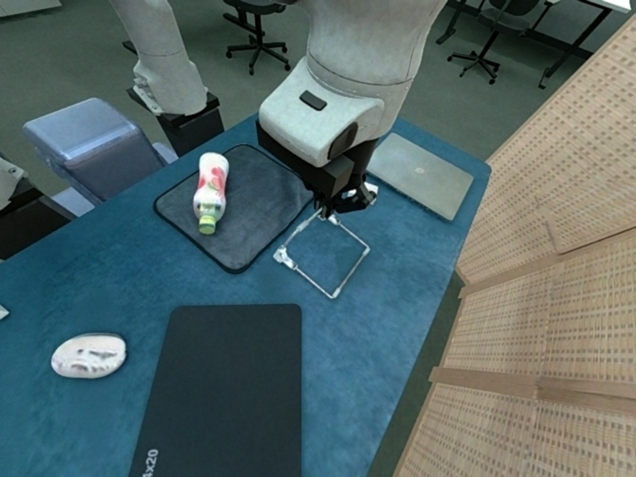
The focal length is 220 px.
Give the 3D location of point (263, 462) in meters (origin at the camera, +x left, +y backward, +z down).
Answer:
(0.081, -0.330, 0.335)

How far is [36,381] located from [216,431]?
294mm

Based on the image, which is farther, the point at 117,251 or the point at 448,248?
the point at 448,248

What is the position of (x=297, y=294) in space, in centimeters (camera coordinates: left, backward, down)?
(4.2, -45.8, 11.6)

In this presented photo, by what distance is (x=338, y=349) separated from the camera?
417mm

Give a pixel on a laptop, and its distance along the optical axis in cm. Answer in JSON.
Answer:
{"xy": [401, 161], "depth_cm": 67.3}

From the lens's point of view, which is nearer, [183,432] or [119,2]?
[183,432]

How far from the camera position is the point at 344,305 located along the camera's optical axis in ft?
1.505

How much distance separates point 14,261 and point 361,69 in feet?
2.261

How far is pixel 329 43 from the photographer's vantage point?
0.145m

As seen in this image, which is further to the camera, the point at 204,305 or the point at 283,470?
the point at 204,305

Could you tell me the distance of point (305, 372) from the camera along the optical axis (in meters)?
0.394

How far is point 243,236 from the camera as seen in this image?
49.9 cm

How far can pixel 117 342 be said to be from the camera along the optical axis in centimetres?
37.0

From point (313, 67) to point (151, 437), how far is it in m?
0.515

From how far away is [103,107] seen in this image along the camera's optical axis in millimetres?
609

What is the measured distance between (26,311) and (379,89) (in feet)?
2.118

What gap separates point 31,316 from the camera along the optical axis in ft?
1.263
